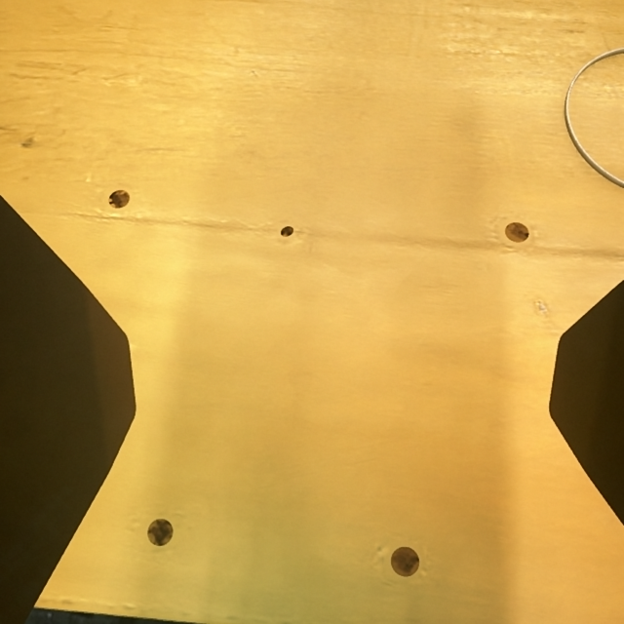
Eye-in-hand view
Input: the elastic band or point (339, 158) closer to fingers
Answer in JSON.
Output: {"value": "point (339, 158)"}
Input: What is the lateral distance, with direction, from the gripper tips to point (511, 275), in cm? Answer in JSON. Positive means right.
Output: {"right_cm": 7}
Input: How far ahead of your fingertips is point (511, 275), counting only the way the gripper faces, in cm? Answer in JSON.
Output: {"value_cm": 17}
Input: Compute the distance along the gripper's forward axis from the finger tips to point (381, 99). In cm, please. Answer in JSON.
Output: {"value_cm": 23}
